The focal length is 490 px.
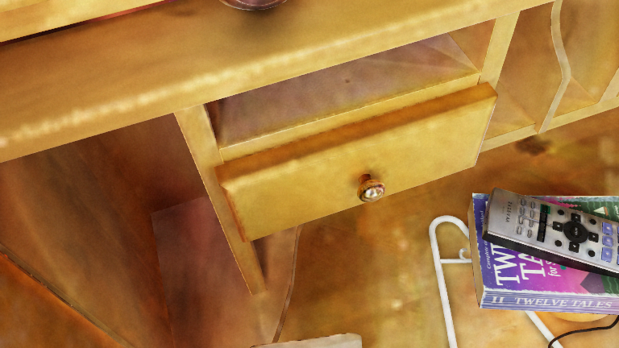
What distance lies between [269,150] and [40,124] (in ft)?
0.549

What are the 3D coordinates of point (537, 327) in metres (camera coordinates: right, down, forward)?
(0.226, 0.152, 0.482)

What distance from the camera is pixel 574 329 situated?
0.478m

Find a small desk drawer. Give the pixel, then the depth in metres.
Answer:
[359,162], 0.348 metres

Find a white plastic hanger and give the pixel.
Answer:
[462, 259]

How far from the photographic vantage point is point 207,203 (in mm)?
577

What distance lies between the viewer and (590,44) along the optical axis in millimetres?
424

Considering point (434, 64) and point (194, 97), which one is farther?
point (434, 64)

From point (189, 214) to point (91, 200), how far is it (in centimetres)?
19.5

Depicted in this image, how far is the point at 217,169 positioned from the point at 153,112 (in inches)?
5.09

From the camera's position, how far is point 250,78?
0.202 m

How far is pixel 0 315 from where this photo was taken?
22.7 centimetres

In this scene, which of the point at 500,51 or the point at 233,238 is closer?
the point at 500,51

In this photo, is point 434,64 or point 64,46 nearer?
point 64,46

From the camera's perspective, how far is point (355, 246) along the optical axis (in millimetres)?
550

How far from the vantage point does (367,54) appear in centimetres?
21.7

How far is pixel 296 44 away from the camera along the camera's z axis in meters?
0.198

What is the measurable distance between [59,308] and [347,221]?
342mm

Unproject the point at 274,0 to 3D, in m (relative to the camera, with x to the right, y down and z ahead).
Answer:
(-0.013, -0.066, 0.184)
